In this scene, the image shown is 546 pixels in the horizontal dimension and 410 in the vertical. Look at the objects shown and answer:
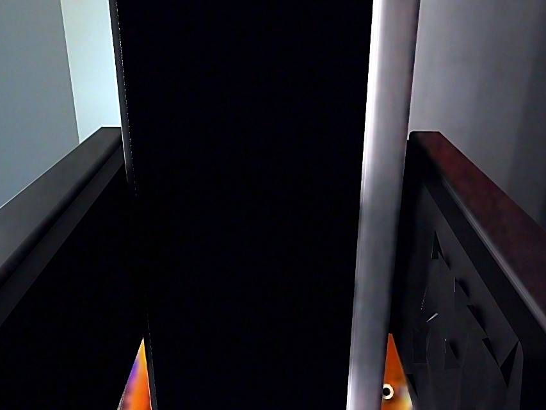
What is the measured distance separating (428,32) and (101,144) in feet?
1.015

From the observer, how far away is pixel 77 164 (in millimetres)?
61

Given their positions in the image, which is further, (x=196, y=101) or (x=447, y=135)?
(x=447, y=135)

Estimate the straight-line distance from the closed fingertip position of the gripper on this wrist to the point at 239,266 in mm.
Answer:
15

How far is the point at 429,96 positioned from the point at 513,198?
15.6cm

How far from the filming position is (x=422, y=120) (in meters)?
0.338

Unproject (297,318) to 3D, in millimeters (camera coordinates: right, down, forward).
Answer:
(3, 13, 68)

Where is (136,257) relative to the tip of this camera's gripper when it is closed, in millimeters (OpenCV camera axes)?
(-15, 4, -14)

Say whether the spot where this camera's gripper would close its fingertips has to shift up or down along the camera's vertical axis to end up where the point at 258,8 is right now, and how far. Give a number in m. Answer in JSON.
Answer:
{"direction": "up", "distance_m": 0.021}

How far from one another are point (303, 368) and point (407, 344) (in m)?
0.014

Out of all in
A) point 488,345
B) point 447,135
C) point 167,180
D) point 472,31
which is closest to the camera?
point 488,345

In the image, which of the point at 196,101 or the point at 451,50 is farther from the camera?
the point at 451,50

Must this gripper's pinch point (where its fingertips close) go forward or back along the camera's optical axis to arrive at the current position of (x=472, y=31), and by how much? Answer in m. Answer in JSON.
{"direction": "forward", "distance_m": 0.165}

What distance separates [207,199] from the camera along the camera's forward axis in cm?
6.2

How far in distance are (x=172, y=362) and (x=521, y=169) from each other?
142 mm

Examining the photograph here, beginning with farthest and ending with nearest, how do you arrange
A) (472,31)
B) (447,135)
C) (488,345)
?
(447,135)
(472,31)
(488,345)

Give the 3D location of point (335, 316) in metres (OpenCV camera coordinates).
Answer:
(0.007, 0.013, 0.067)

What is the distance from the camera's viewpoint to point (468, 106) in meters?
0.240

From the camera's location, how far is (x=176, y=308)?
67mm

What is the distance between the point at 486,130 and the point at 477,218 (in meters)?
0.179

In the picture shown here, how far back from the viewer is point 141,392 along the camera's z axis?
1.055 feet

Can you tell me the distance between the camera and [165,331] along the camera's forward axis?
0.225 ft

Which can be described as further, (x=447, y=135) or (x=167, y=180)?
(x=447, y=135)

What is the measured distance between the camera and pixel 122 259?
62 mm

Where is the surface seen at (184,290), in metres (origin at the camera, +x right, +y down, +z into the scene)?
(-0.010, 0.010, 0.066)

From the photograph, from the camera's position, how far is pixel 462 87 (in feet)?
0.830
